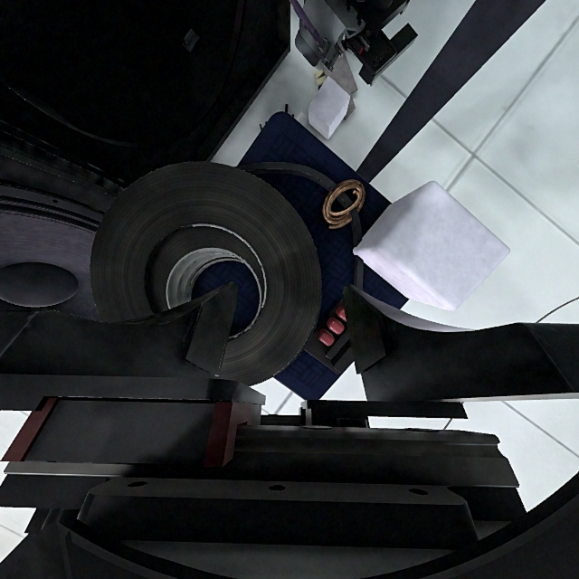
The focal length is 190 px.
Robot, how far forward along the gripper's axis is the white foam block at x=413, y=235 from your fingertips, in cm? -> In the pointing direction, the distance still to close between the jaws and the white foam block at x=413, y=235 is 3.3 centimeters.
Robot, how far forward along the gripper's axis is pixel x=412, y=197 from your fingertips, in cm? -> In the pointing direction, the distance still to close between the jaws and pixel x=412, y=197 is 6.2 centimeters.
Robot, how far forward along the gripper's axis is pixel x=317, y=39 from your fingertips, in cm? -> In the pointing direction, the distance still to close between the jaws and pixel x=317, y=39 is 26.6 centimeters.
Robot, how far forward along the gripper's axis is pixel x=75, y=144 from your fingertips, in cm? -> In the pointing direction, the distance still to close between the jaws and pixel x=75, y=144 is 25.6 centimeters.
what sideways move puts the gripper in line with the white foam block at x=413, y=235, in cm? -> The horizontal offset in the image from the tool tip to the white foam block at x=413, y=235 is 9.7 centimeters to the right.
In this wrist-cam shot, is pixel x=412, y=197 right of the fingers? Answer yes or no. -> Yes.
Does reaching pixel x=75, y=144 mean moving the hand left or right? -> Pixel x=75, y=144 lies to the gripper's left.
